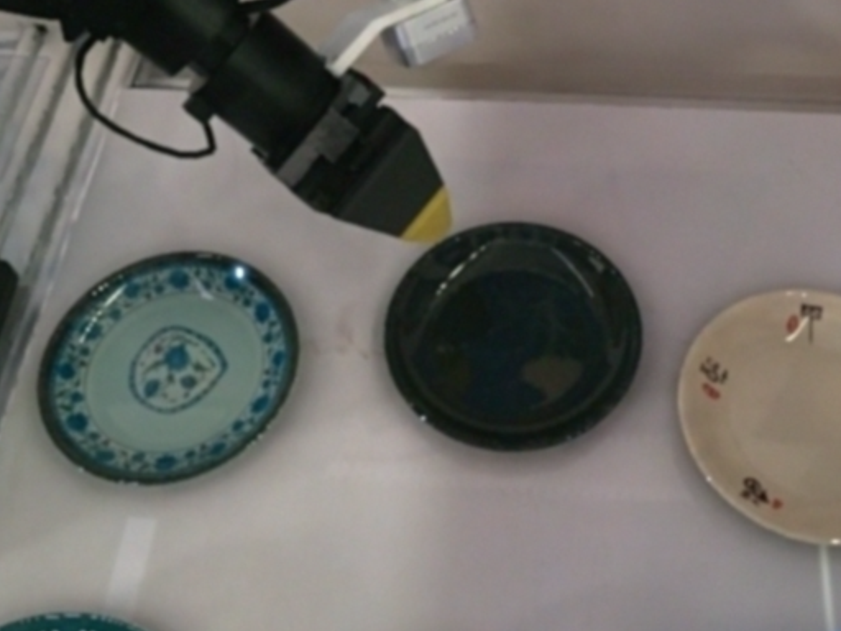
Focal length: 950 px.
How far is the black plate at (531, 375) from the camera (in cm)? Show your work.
Physical size ~ 15.2 cm
Edges: (382, 336), (643, 336)
Size in pixels = 643 - 382 = 261 px
Depth = focal length * physical size / size in pixels = 950 * 15.2 / 261 = 55.3 cm
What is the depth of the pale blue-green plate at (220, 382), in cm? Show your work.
Physical size ~ 15.2 cm
Edges: (46, 430), (292, 307)
Size in pixels = sqrt((292 - 46)**2 + (430 - 307)**2) = 275 px
Depth = focal length * physical size / size in pixels = 950 * 15.2 / 275 = 52.5 cm
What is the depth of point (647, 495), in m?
0.528
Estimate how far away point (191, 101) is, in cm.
45.7
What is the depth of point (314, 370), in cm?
57.2
